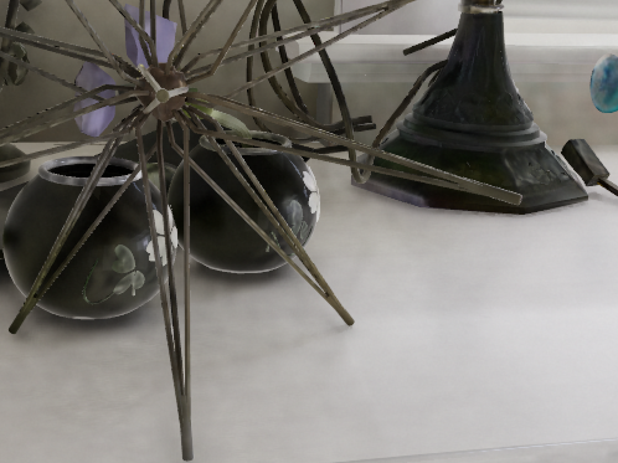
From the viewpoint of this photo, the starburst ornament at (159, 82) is 42.4 cm away.
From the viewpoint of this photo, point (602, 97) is 80.0 cm away.
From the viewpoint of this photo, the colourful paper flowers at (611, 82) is 79.8 cm away.
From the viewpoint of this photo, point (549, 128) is 87.8 cm away.
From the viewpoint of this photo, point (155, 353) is 47.6 cm away.
